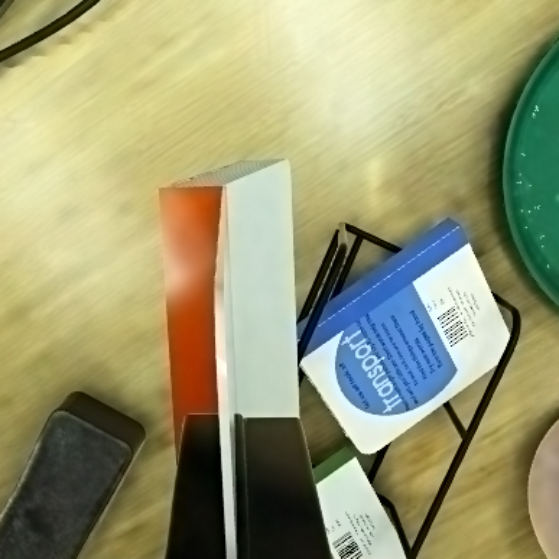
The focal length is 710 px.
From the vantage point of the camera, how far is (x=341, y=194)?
384mm

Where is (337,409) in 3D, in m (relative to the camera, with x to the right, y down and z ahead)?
(0.028, 0.064, 0.362)

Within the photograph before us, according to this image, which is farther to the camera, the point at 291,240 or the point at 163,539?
the point at 163,539

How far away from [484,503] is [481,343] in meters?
0.103

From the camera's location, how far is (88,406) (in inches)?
15.63

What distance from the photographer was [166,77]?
14.59 inches

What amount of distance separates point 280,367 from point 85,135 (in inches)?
8.93

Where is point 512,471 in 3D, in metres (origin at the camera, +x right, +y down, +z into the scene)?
(0.129, 0.107, 0.417)

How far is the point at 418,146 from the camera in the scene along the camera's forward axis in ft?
1.241

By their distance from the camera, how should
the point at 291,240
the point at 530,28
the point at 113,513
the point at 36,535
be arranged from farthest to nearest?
the point at 113,513
the point at 36,535
the point at 530,28
the point at 291,240

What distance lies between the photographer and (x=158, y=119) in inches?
14.78

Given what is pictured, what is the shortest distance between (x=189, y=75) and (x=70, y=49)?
67 millimetres

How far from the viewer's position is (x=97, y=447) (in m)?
0.384

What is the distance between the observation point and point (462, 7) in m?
0.363

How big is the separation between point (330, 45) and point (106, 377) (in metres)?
0.223

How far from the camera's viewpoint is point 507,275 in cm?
39.3
